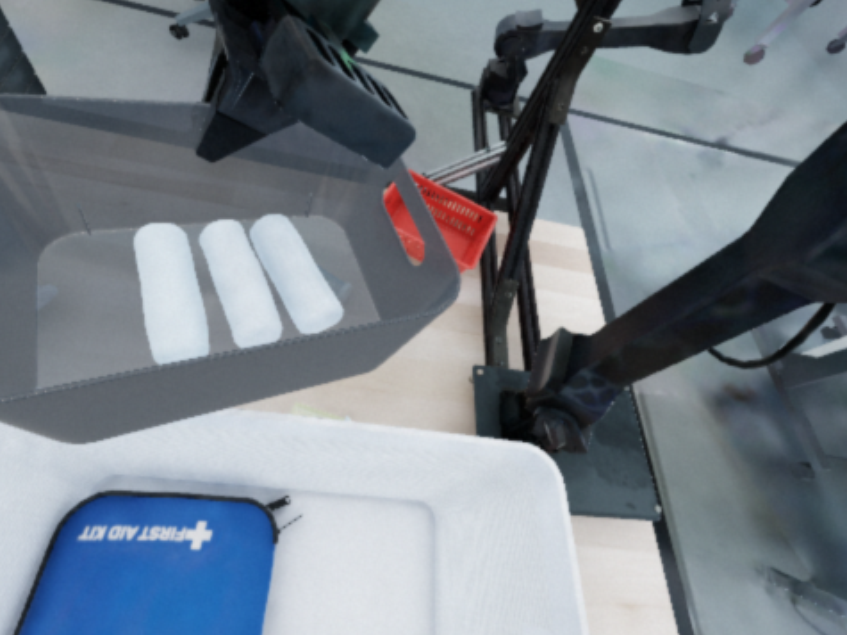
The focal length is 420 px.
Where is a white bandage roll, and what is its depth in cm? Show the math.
Location: (316, 311)
Edges: (274, 284), (314, 262)
Size in pixels = √((314 − 274)² + (284 − 262)²) = 46 px
True size ≈ 2.6 cm
Depth = focal length × true size / size in pixels = 420 × 2.6 / 46 = 23.7 cm
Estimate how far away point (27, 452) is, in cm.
29.5
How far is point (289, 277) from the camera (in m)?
0.237
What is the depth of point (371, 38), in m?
0.191
